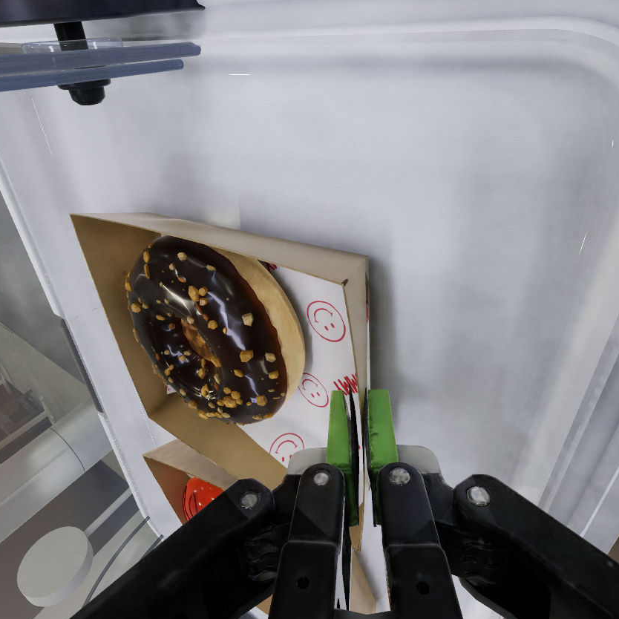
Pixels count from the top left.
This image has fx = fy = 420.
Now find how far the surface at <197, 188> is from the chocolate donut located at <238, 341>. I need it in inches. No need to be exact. 3 inches
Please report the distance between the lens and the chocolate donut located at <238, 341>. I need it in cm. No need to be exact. 16 centimeters
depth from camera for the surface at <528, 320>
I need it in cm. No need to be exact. 13 centimeters
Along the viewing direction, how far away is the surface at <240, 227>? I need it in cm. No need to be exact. 17 centimeters
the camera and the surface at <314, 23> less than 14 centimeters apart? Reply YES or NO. YES
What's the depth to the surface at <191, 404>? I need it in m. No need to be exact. 0.20 meters
